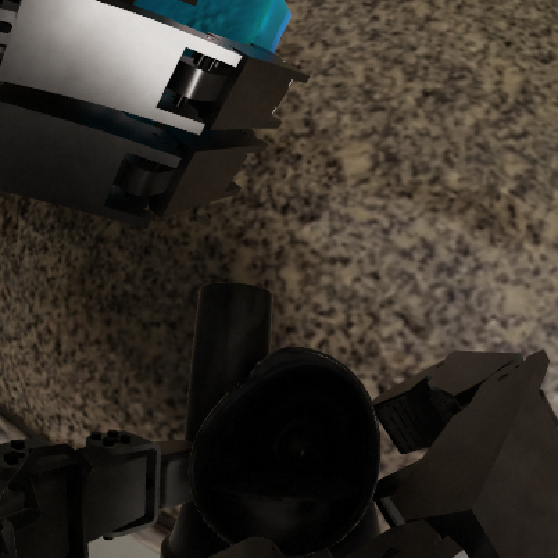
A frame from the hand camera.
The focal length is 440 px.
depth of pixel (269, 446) About 20.3 cm
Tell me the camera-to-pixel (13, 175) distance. About 10.1 cm
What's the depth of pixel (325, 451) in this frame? About 19.8 cm
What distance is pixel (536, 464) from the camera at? About 6.4 cm
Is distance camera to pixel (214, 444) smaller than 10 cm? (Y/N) N
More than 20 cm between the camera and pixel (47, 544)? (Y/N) N
